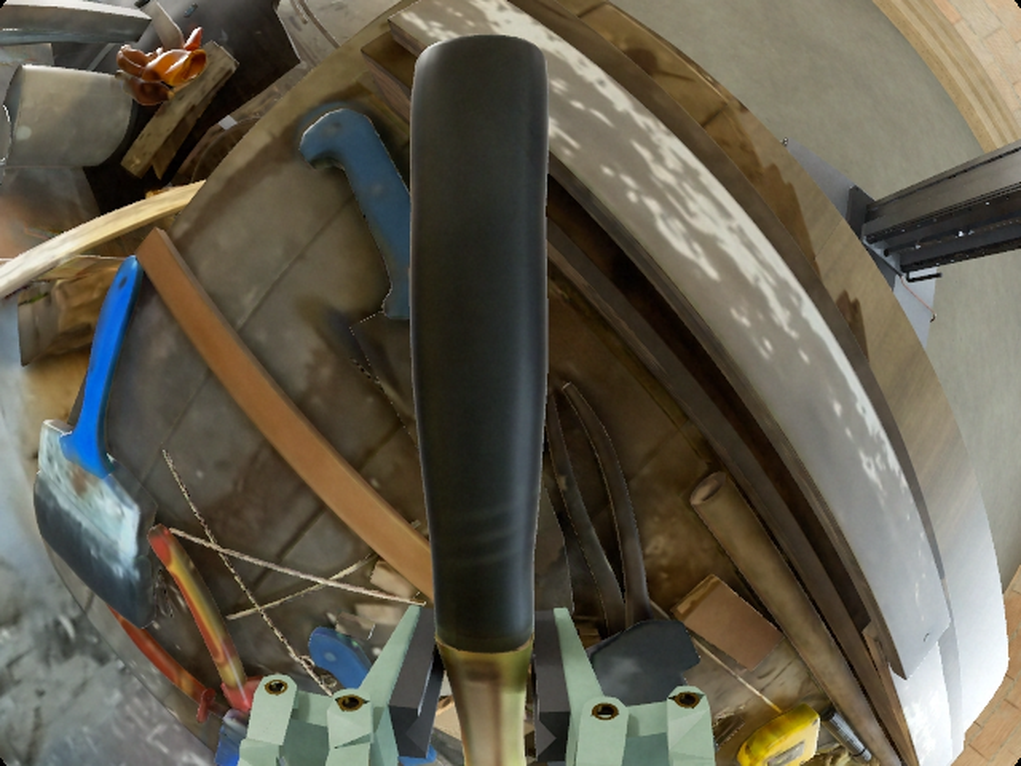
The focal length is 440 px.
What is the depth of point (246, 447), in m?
0.196
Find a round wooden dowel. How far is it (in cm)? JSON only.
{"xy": [725, 516], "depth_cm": 17.9}
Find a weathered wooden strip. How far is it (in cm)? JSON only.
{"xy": [642, 181], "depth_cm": 12.6}
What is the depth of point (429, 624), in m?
0.122
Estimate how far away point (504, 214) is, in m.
0.085
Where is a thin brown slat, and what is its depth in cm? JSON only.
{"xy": [310, 455], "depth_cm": 18.4}
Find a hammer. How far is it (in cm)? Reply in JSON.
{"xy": [490, 388], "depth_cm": 9.0}
